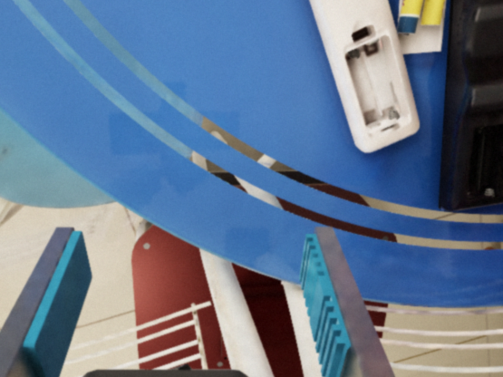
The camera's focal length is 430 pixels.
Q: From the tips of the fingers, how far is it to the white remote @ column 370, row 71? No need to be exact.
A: 17 centimeters
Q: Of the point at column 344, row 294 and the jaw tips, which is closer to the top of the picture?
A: the jaw tips
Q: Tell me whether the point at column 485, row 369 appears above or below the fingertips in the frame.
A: below
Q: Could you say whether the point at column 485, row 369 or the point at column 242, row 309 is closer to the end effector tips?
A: the point at column 242, row 309
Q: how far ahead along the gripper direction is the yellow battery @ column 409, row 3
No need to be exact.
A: 14 centimeters
